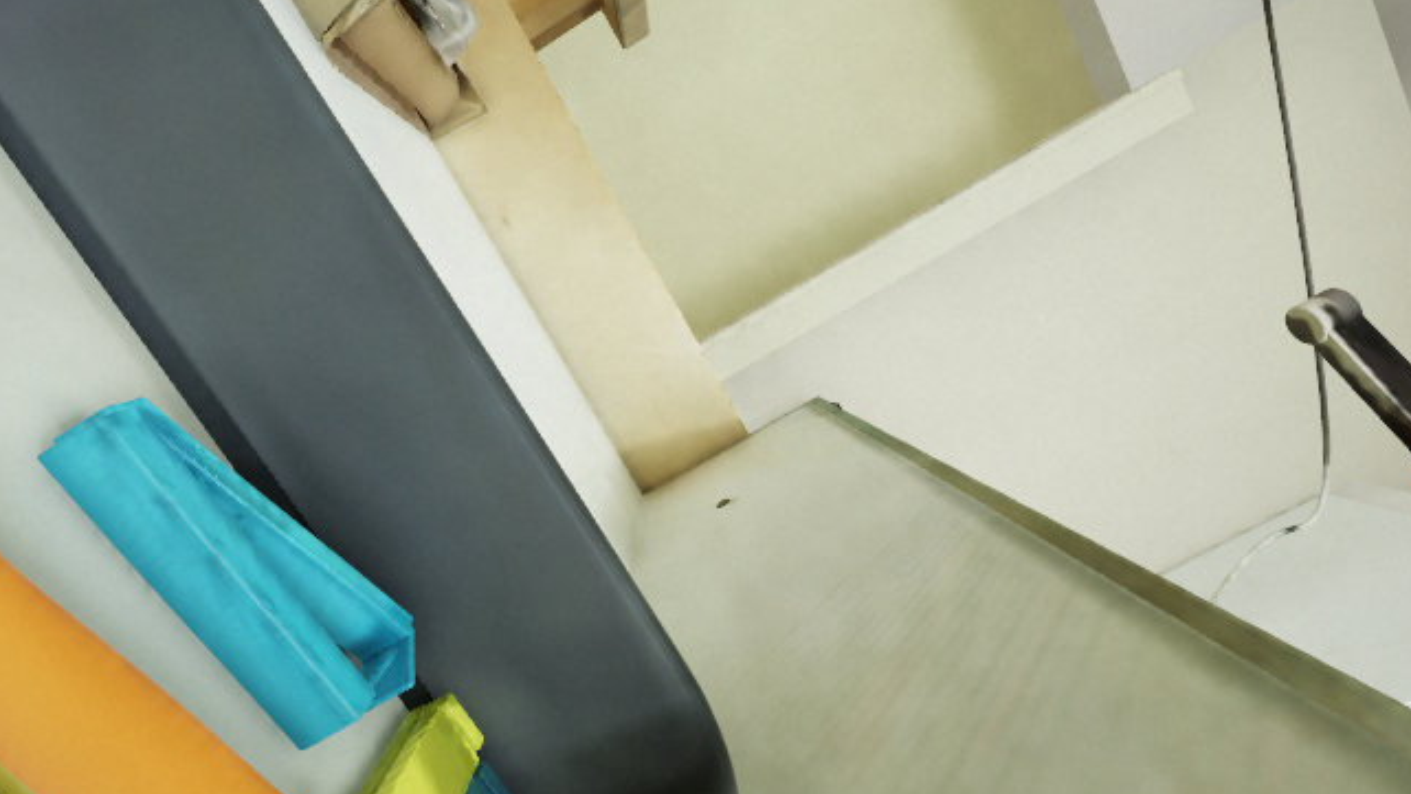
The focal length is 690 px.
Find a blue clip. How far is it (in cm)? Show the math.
Location: (130, 484)
Edges: (104, 407), (376, 705)
Size in the image = sqrt((376 - 104)**2 + (705 - 407)**2) = 403 px
True size ~ 5.4 cm
Distance = focal length * true size / size in the image = 690 * 5.4 / 403 = 9.2 cm
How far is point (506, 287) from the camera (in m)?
0.475
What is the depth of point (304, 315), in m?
0.120
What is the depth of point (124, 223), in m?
0.114
